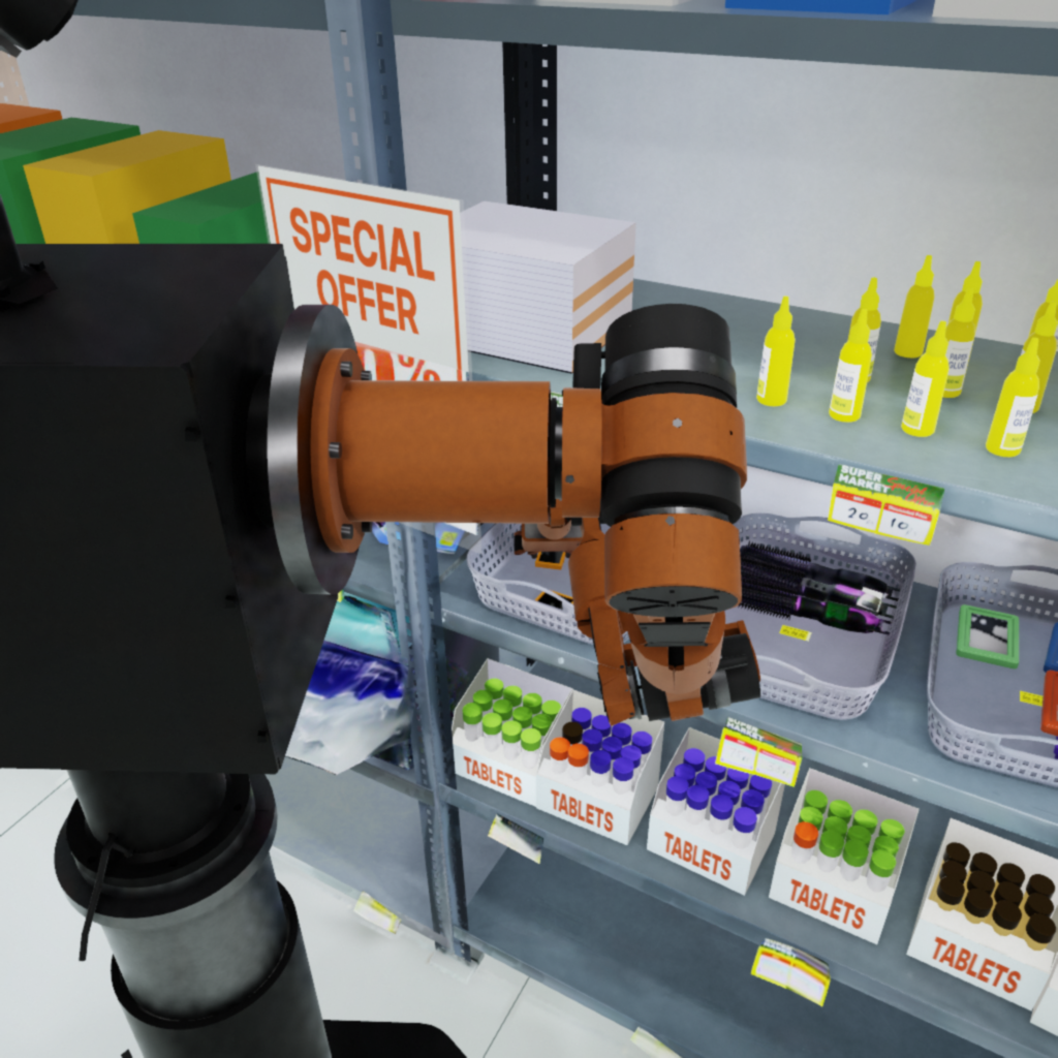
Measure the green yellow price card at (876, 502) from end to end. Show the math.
Physical span ≈ 10.3 cm
Endpoints: (831, 492), (937, 517)
Span in the image = √((937 - 831)² + (517 - 492)²) = 109 px
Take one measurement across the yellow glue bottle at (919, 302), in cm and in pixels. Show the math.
Physical span ≈ 12.0 cm
Endpoints: (907, 357), (930, 255)
Span in the image = √((930 - 907)² + (357 - 255)²) = 105 px
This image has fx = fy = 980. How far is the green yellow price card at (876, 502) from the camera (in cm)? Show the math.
Depth = focal length × physical span / span in the image = 980 × 10.3 / 109 = 92.6 cm
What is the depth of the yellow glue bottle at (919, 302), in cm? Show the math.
Depth = focal length × physical span / span in the image = 980 × 12.0 / 105 = 112.0 cm
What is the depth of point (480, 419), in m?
0.526
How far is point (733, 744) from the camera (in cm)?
123.3
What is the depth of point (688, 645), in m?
0.643
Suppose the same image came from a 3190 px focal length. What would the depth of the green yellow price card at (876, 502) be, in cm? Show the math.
Depth = focal length × physical span / span in the image = 3190 × 10.3 / 109 = 301.4 cm
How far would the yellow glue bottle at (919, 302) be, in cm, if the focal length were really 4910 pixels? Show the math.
Depth = focal length × physical span / span in the image = 4910 × 12.0 / 105 = 561.1 cm
